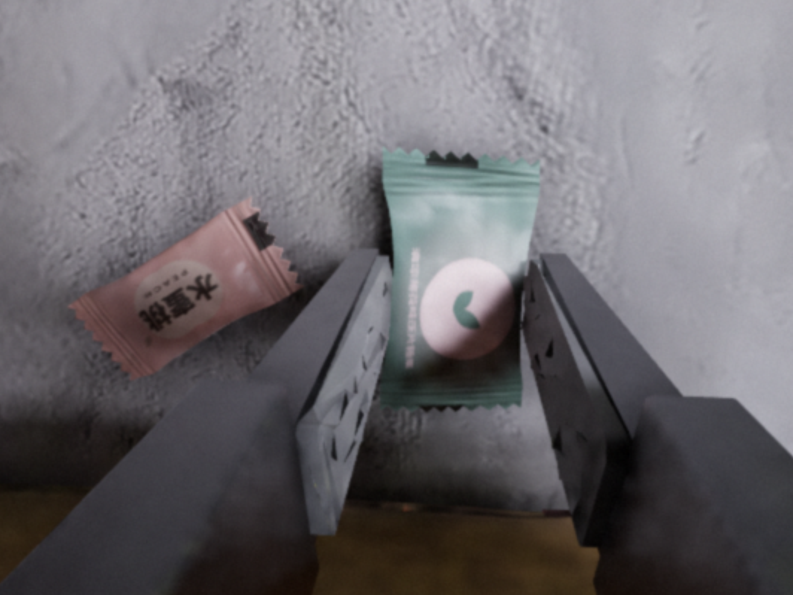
Along the approach direction, how far is the pink small snack packet at column 145, row 337 past the fingertips (centimetres)?
0.7 cm
sideways and vertical correction to aim the gripper at the pink small snack packet at column 145, row 337 (centimetres)?
left: 7.0 cm, down: 1.7 cm
